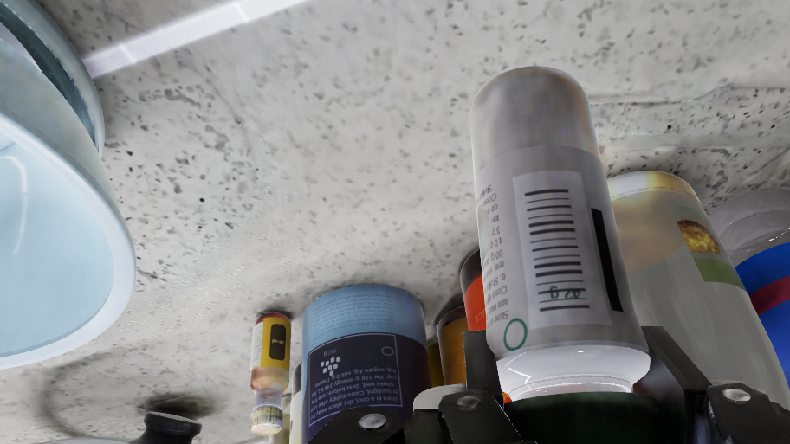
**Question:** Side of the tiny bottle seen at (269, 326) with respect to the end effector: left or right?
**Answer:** left

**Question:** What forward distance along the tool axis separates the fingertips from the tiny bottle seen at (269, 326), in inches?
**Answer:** 8.8 in

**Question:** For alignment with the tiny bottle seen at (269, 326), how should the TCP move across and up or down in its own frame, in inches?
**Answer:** left: 5.7 in, then down: 3.3 in

